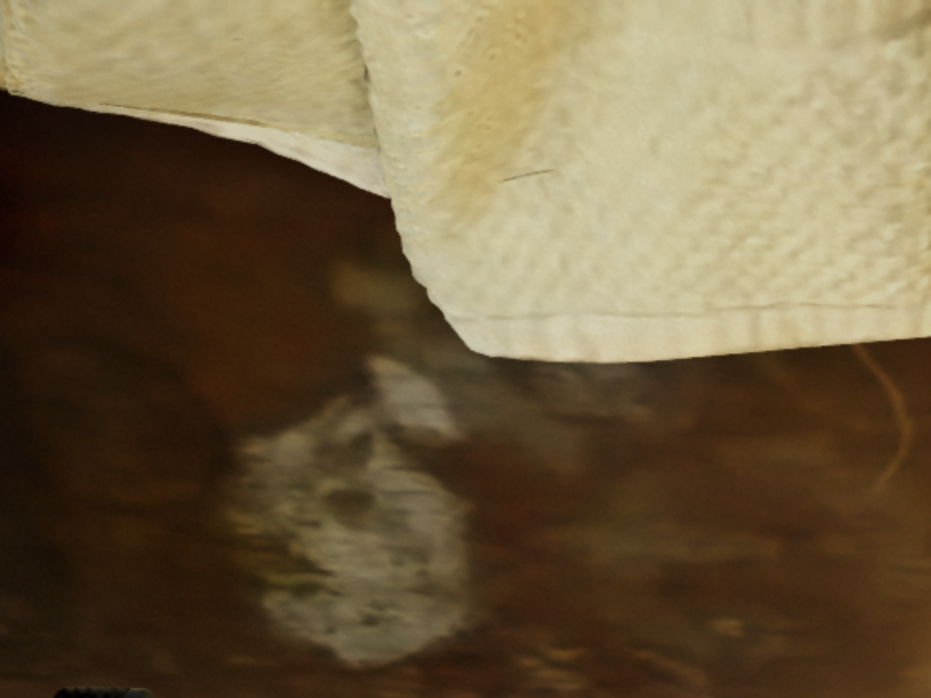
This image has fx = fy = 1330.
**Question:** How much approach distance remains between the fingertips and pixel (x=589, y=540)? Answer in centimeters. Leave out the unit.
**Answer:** 11

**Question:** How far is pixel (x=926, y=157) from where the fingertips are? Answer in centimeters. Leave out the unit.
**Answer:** 8

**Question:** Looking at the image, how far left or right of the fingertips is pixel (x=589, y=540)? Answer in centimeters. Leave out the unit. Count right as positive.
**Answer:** -1

